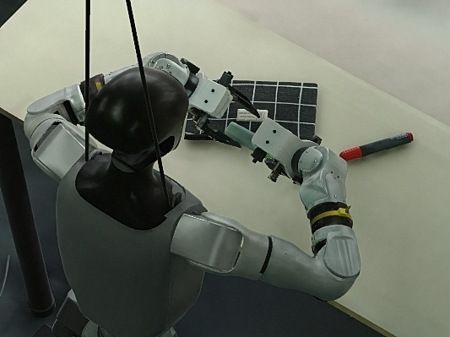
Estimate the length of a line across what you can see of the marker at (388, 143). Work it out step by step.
Actual span ≈ 9.1 cm
Edge pixels: (361, 151), (412, 136)
Apparent span = sqrt((412 - 361)^2 + (151 - 136)^2) = 53 px
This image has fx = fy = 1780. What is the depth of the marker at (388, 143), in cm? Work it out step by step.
Distance from the camera = focal length * actual span / apparent span = 1780 * 9.1 / 53 = 305.6 cm
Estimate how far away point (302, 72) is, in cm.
304.9
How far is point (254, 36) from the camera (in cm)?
309.8
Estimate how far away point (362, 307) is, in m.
2.769
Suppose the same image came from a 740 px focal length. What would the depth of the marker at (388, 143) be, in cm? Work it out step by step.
Distance from the camera = focal length * actual span / apparent span = 740 * 9.1 / 53 = 127.1 cm
